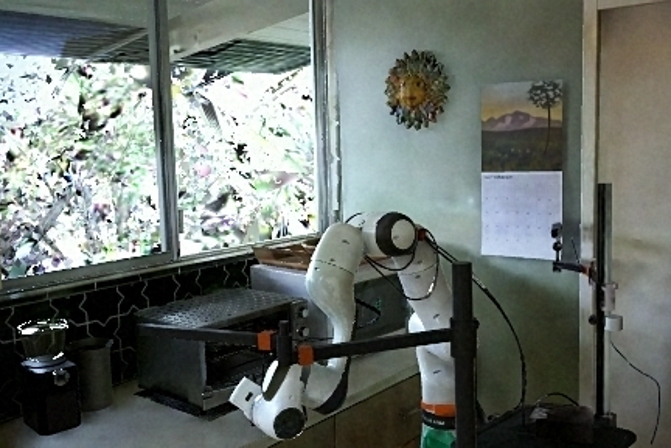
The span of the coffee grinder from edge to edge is 0.16 m.
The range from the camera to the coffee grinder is 1.80 m.
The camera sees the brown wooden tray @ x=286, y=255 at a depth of 2.60 m.
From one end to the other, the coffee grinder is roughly 0.30 m.
